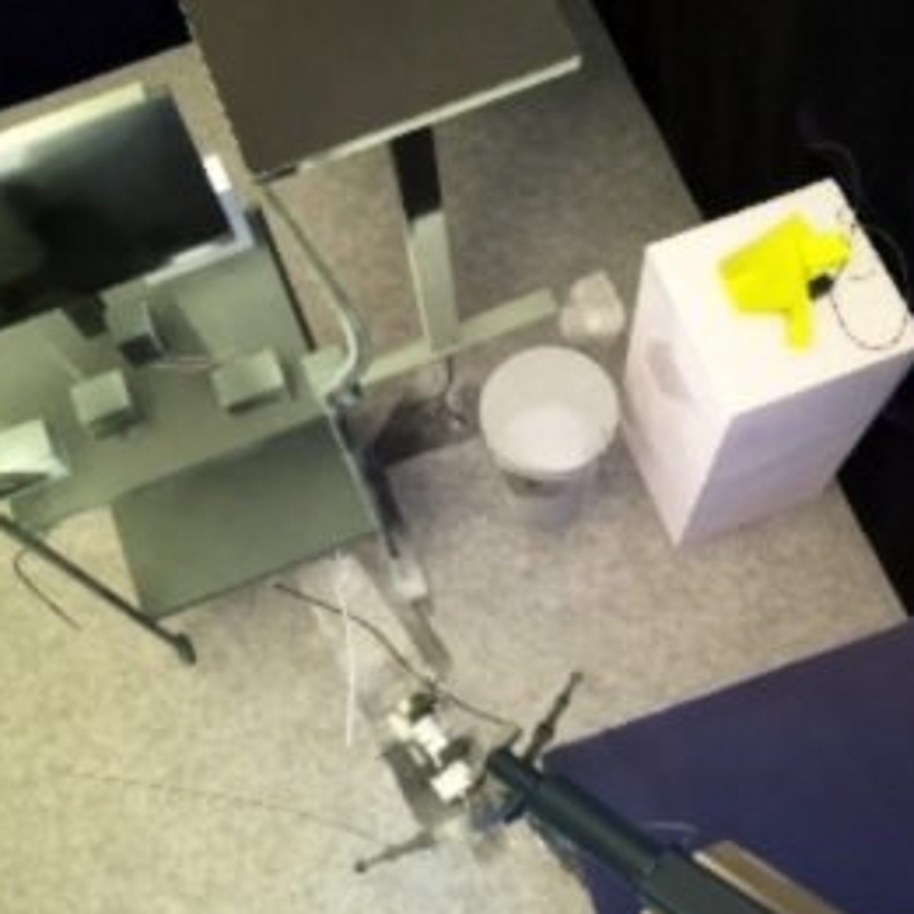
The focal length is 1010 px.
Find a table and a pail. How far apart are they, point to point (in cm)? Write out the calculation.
Table: at (309, 103), depth ≈ 171.5 cm
Pail: at (527, 400), depth ≈ 202.1 cm
Difference in the image plane ≈ 59.1 cm
Depth difference = 202.1 - 171.5 = 30.6 cm
Straight-line distance = √(difference in the image plane² + depth difference²) = √(59.1² + 30.6²) = 66.6 cm
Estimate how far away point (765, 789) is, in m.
1.37
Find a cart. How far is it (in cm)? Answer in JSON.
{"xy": [110, 400], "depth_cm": 157.3}
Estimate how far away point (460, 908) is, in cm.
218.4
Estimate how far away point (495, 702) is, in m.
2.31
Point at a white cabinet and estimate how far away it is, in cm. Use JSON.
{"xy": [726, 442], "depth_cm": 182.0}
